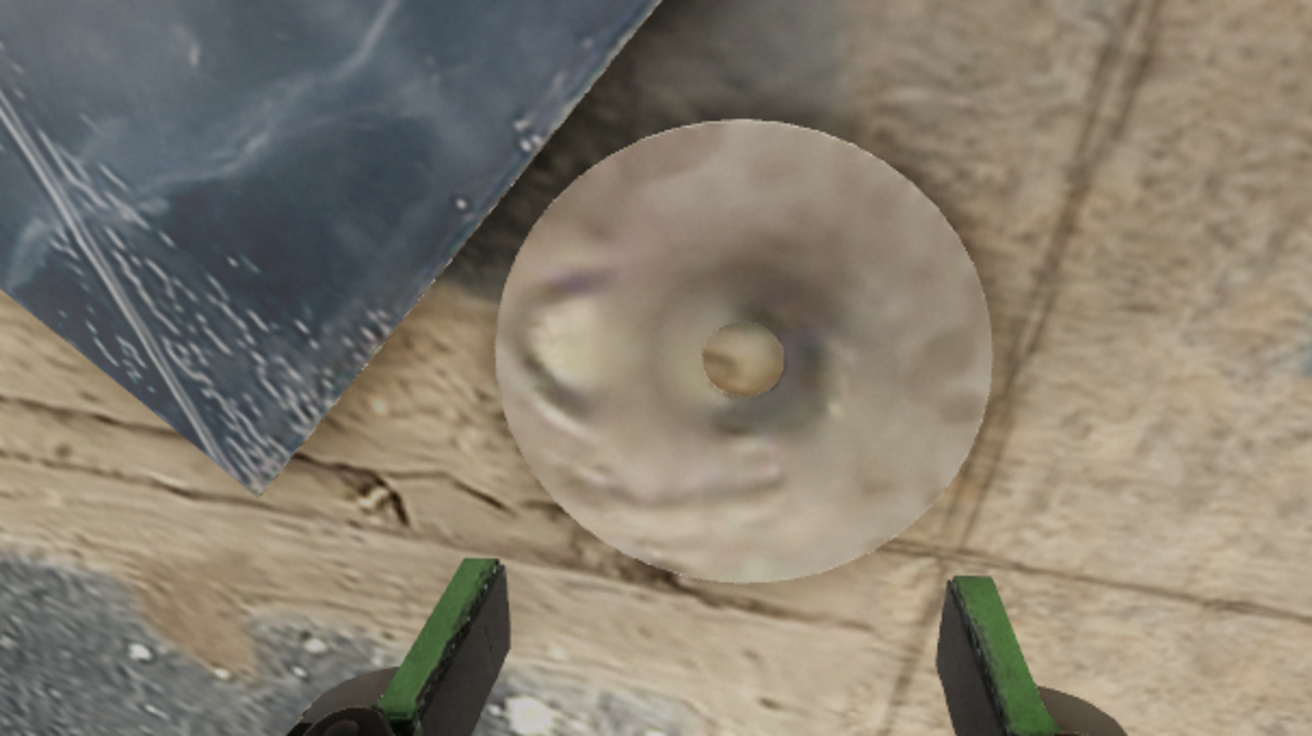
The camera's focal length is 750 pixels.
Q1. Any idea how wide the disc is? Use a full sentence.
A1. A grasp on the disc requires a jaw opening of about 10 cm.

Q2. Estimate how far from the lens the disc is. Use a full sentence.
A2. Looking through the camera, the disc is about 14 cm away.

